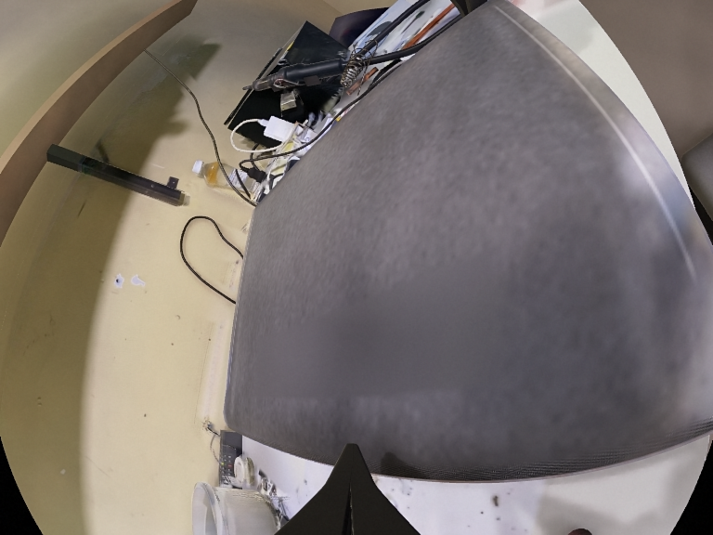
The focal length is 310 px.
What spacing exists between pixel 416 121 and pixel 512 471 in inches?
7.12

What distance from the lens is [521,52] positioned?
0.117 meters

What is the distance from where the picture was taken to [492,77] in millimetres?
129

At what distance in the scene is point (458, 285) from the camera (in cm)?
11.6

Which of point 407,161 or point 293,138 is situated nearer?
point 407,161

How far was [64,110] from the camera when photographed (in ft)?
1.112

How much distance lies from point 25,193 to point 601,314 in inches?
28.55

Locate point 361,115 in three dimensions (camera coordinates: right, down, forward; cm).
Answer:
(0.4, -12.1, 22.5)

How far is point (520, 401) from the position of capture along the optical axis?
82 millimetres

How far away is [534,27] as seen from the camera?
11.2cm

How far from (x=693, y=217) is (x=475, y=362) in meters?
0.090

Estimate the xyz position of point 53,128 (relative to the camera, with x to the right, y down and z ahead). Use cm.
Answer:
(-56.1, -25.7, 32.7)

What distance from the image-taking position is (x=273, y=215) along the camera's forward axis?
304 mm

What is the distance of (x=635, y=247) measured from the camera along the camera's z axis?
6.6 cm

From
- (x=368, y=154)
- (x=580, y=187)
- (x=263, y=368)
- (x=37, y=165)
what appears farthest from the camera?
(x=37, y=165)

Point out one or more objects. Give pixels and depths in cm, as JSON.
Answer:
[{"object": "large dark grey box", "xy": [546, 332], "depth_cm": 8.3}, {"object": "black hot air gun", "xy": [321, 71], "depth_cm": 41.9}, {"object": "white phone charger", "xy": [272, 129], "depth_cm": 54.2}]

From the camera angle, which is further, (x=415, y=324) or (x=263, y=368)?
(x=263, y=368)

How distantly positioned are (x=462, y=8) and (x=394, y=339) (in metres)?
0.254
